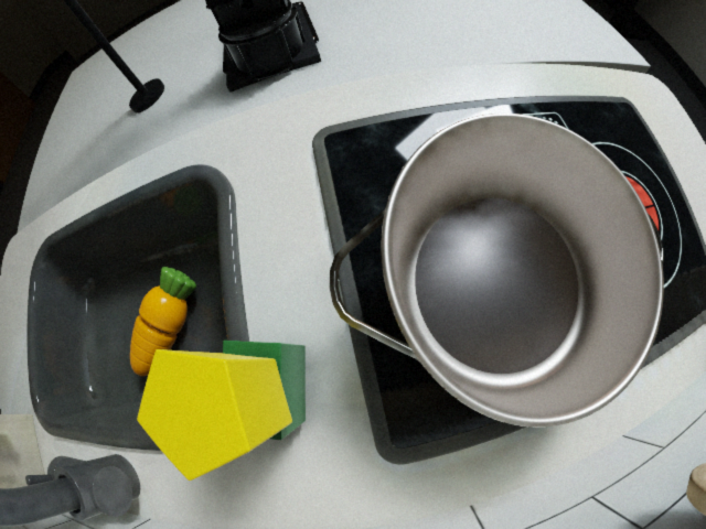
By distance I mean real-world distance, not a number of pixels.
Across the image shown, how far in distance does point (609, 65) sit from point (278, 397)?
665 millimetres

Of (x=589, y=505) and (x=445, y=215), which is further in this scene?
(x=445, y=215)

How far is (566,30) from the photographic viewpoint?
0.357 meters

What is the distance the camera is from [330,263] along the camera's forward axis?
6.33 inches

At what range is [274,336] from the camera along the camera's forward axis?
153 mm

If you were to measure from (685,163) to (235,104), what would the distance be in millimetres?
510

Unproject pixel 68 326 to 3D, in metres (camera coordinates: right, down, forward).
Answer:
(-0.278, 0.061, 0.212)

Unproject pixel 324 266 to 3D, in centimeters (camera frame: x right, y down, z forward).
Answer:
(-1.4, 0.1, 16.1)

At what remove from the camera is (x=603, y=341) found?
10.8cm

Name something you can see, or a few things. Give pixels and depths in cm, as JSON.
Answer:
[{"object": "pot", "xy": [498, 244], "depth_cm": 14.8}, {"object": "yellow block", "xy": [252, 407], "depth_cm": 7.9}]

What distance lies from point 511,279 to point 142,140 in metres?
0.490

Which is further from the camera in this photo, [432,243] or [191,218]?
[191,218]

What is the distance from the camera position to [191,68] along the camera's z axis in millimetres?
403

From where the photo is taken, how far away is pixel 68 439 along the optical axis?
140mm

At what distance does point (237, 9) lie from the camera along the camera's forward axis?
10.81 inches

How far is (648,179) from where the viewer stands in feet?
0.488

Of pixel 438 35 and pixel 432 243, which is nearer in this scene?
pixel 432 243

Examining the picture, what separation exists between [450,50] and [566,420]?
0.448m
